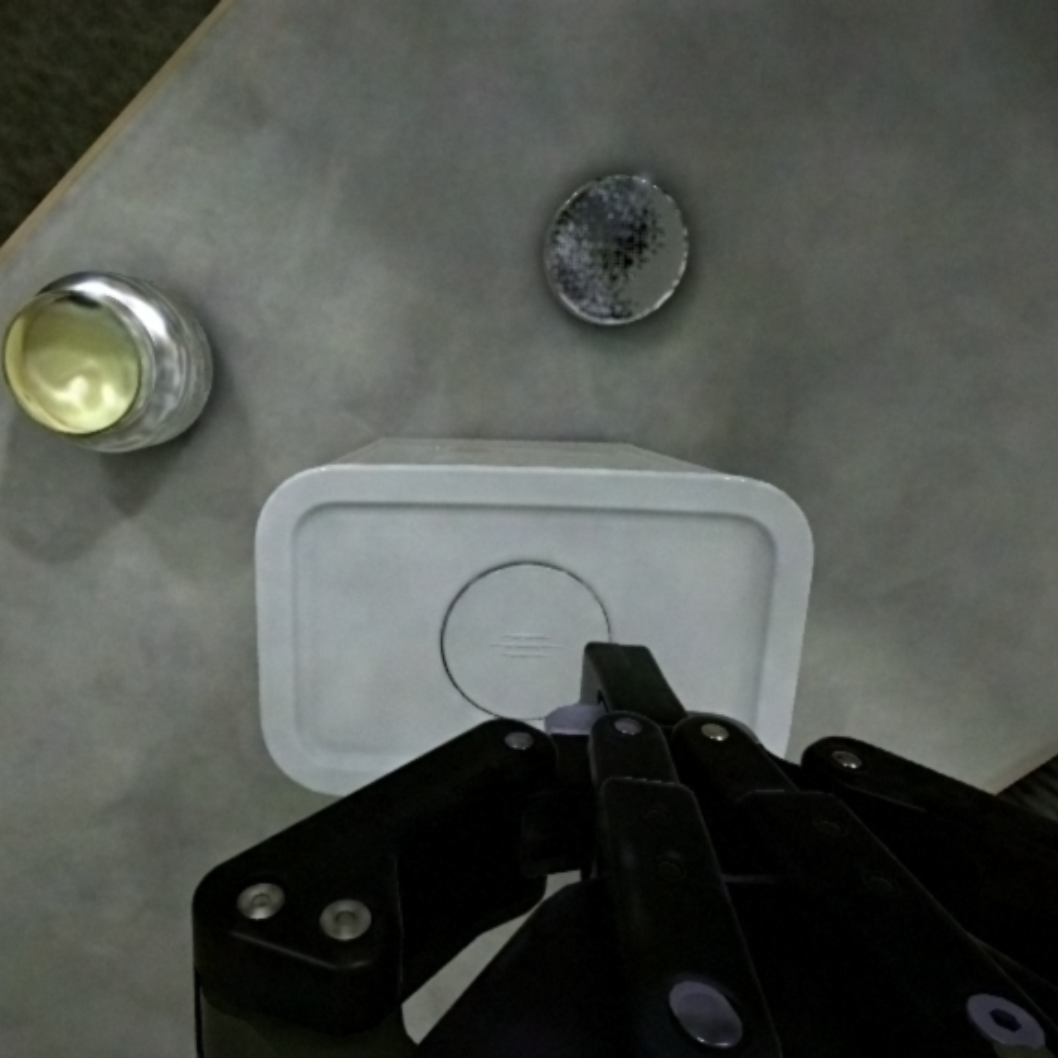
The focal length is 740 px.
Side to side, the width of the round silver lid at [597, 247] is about 6.4 cm.
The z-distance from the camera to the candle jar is 31.9 cm.
